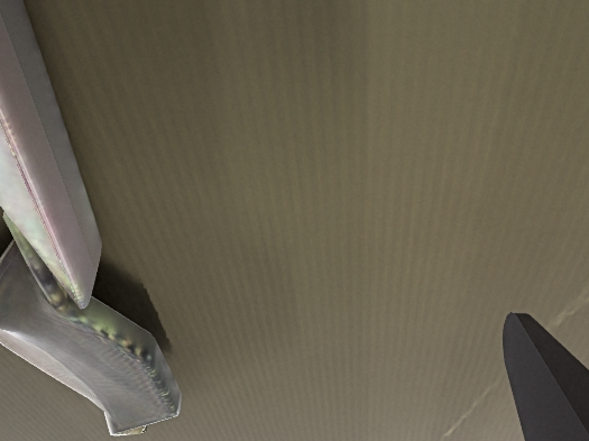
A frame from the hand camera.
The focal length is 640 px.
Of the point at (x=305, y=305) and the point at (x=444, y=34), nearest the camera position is the point at (x=444, y=34).
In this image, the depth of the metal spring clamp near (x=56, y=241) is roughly 13.7 centimeters.
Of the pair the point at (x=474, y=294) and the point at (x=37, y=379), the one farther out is the point at (x=37, y=379).
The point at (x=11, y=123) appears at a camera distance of 11.1 centimeters.
